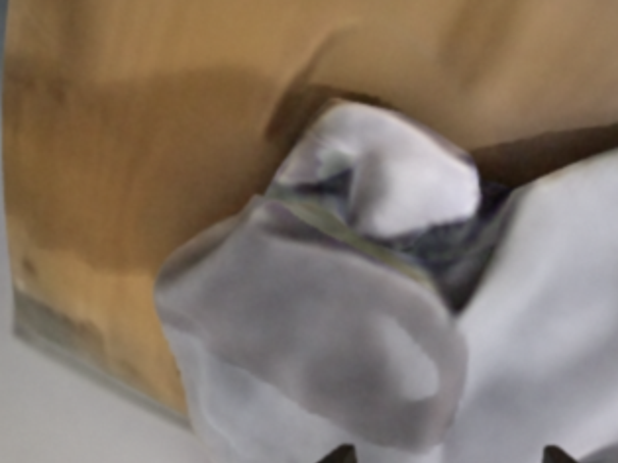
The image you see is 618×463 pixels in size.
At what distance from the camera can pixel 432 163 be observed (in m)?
0.132

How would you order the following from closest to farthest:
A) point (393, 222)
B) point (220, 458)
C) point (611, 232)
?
1. point (611, 232)
2. point (393, 222)
3. point (220, 458)

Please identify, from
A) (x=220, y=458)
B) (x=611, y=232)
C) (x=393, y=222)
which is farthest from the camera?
(x=220, y=458)

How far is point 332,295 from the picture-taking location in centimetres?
12.8

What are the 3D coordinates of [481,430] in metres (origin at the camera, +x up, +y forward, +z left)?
(-0.053, 0.132, -0.045)

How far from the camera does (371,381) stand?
0.412 ft

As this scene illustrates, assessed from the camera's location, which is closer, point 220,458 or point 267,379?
point 267,379

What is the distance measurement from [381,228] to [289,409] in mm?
58

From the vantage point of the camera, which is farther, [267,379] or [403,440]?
[267,379]

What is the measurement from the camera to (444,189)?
135 mm

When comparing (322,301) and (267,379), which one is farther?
(267,379)

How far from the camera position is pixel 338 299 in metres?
0.128

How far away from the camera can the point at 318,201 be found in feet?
0.520

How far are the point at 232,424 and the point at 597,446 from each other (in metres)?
0.119

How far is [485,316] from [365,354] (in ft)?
0.099

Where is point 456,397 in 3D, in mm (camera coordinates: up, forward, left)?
(-41, 126, -36)

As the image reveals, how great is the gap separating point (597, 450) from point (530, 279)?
2.42 inches

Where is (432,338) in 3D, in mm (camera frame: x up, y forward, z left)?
(-25, 122, -29)

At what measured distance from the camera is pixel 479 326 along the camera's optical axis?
0.406 feet

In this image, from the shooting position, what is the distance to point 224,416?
0.574ft

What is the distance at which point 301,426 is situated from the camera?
152 mm

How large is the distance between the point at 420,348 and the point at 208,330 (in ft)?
0.207

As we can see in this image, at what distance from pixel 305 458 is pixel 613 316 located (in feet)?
0.332
